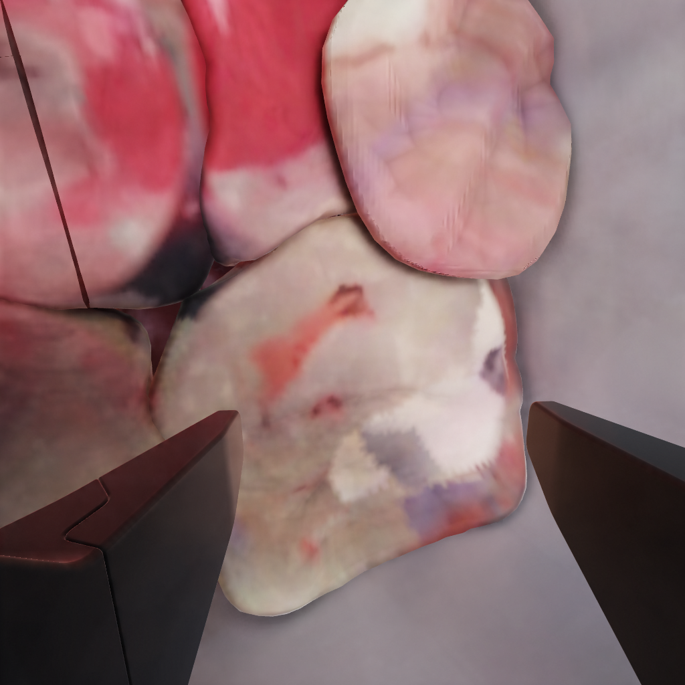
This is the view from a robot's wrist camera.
A string stretched from the surface at <222, 34> to the surface at <568, 477> would measure 7 inches.
distance from the pink cloth at <472, 84> to the surface at <445, 495> is roughly 7 inches
Comparing the surface at <568, 477> with the pink cloth at <472, 84>, the object at greater depth is the pink cloth at <472, 84>.
In camera coordinates, the surface at <221, 173> has a depth of 8 inches.
Of the pair the surface at <445, 495> and the surface at <23, 399>, the one farther out is the surface at <445, 495>.
The segment joining the surface at <338, 224> and the surface at <23, 399> has a length of 5 inches.
